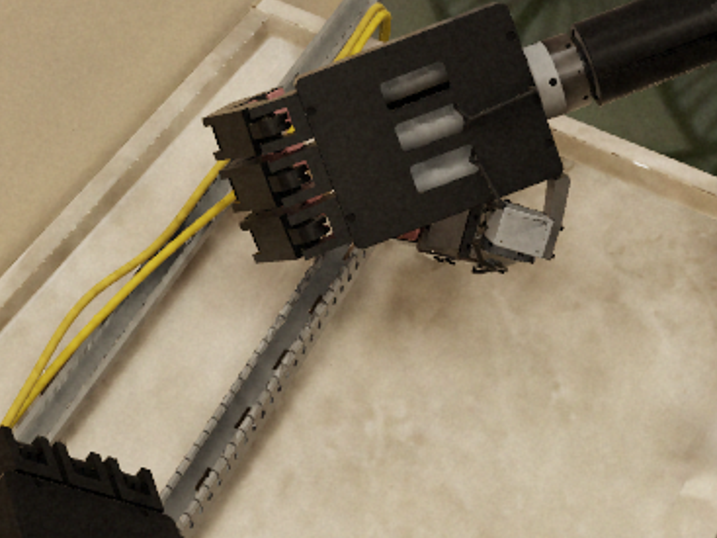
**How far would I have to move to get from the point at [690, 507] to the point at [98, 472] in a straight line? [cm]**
38.1

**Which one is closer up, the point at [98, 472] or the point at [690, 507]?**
point at [98, 472]

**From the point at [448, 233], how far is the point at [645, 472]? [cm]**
19.5

